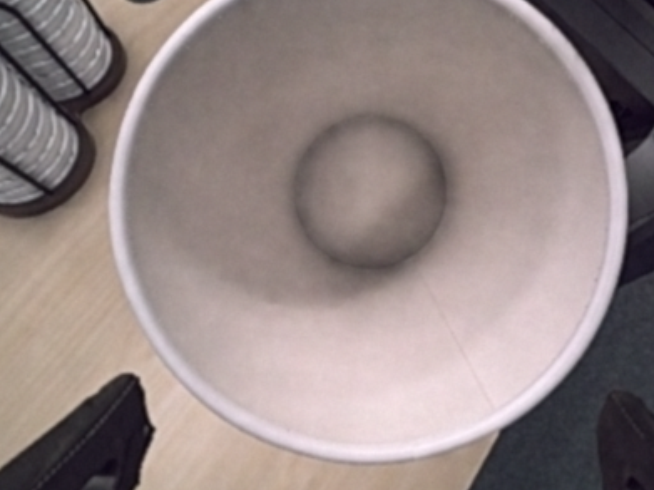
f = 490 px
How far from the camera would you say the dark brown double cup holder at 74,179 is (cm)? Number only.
43

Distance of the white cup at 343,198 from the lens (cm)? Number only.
18

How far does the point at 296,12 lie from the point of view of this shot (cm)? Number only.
9

